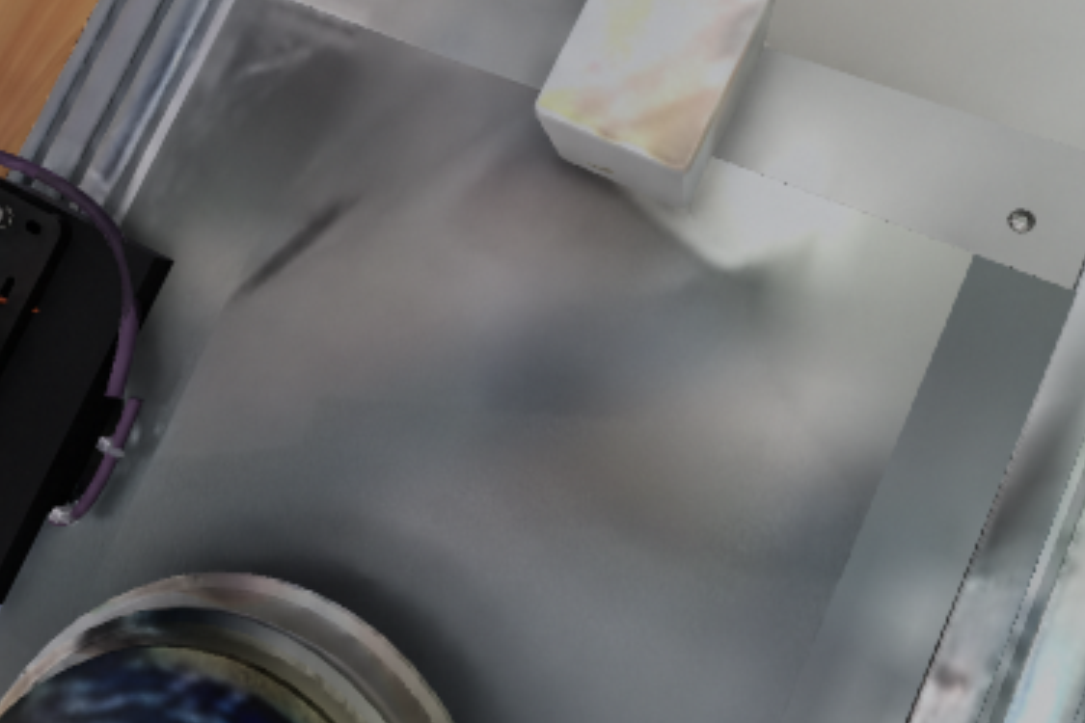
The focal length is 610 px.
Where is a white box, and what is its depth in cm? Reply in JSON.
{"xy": [646, 108], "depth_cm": 23.0}
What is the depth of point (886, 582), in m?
0.246
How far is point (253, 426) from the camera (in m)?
0.301
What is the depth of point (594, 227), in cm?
28.6
